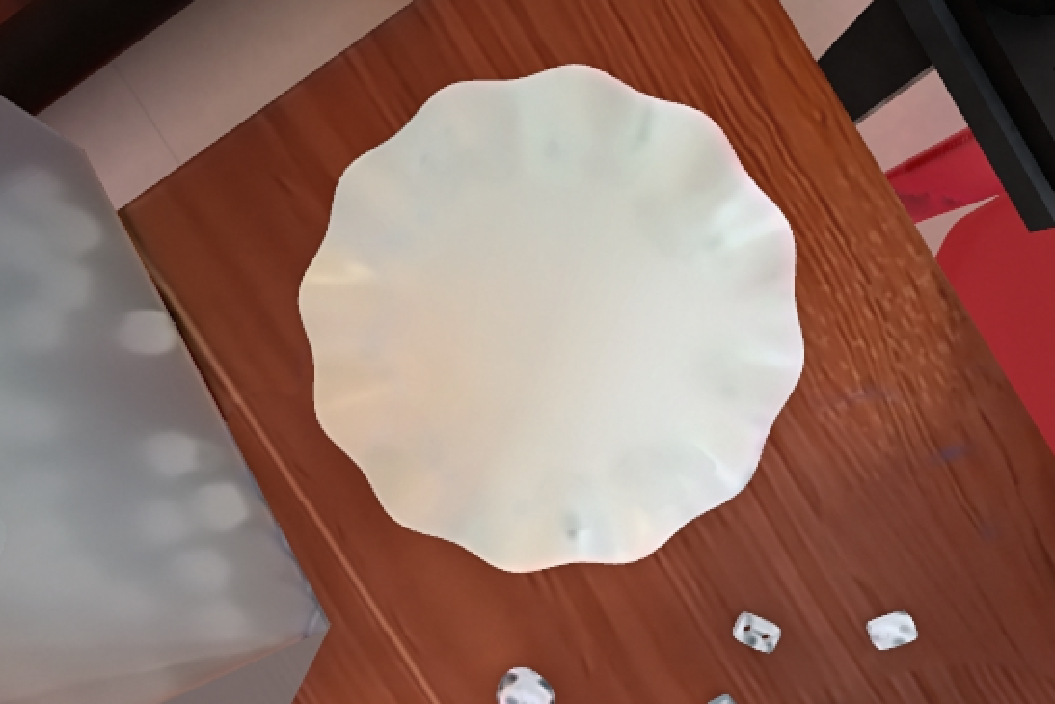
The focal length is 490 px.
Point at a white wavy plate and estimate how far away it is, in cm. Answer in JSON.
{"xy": [575, 411], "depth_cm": 21.0}
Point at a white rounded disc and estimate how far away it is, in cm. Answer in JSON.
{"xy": [523, 699], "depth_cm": 21.9}
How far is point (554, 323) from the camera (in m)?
0.207
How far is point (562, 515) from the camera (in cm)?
20.3
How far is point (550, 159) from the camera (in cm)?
19.6
